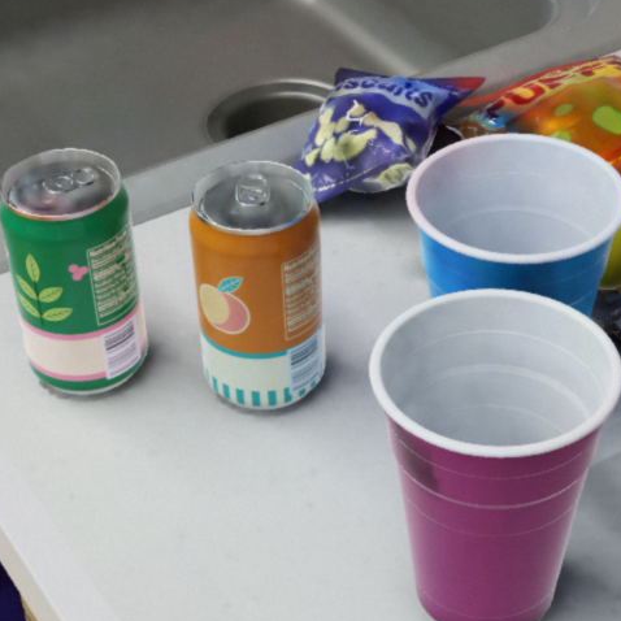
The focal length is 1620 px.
Between the point at <156, 18> and the plum cup at <542, 400>, the distance is 72.7 centimetres.
The depth at the plum cup at <542, 400> is 63.8 centimetres.
By my estimate, the orange can at <269, 247> is 69.1 centimetres from the camera.
In this image, the depth of the point at <556, 73> is roughly 92.4 centimetres.
The real-world distance between the point at <118, 69> and the green can at <72, 328> is approximately 55.1 centimetres.
